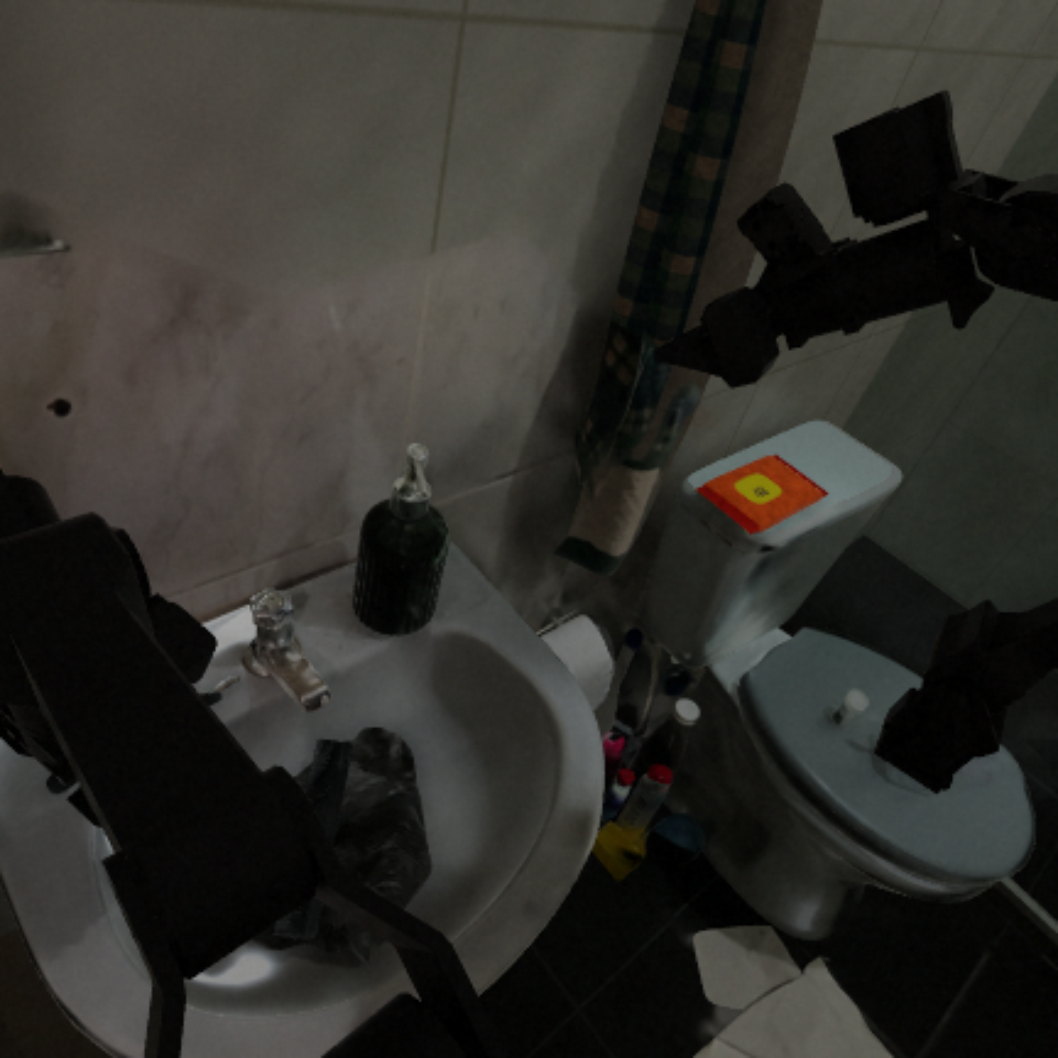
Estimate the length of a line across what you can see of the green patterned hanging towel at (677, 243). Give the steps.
Real size ≈ 6.4 cm
Opposite edges: (631, 231), (705, 251)
Apparent size = √((705 − 631)² + (251 − 231)²) = 77 px
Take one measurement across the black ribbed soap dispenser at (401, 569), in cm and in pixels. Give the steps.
Real size ≈ 7.2 cm
Opposite edges: (357, 564), (442, 574)
Apparent size = √((442 − 357)² + (574 − 564)²) = 86 px
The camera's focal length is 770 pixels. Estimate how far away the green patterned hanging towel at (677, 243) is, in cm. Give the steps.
Depth = focal length × real size / apparent size = 770 × 6.4 / 77 = 64.0 cm
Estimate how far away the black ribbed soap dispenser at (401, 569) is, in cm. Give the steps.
Depth = focal length × real size / apparent size = 770 × 7.2 / 86 = 64.5 cm
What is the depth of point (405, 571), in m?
0.63
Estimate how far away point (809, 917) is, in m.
1.34
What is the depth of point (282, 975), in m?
0.57
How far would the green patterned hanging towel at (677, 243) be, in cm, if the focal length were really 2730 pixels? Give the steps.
Depth = focal length × real size / apparent size = 2730 × 6.4 / 77 = 226.9 cm
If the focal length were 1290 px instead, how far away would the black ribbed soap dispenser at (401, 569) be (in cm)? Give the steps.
Depth = focal length × real size / apparent size = 1290 × 7.2 / 86 = 108.0 cm
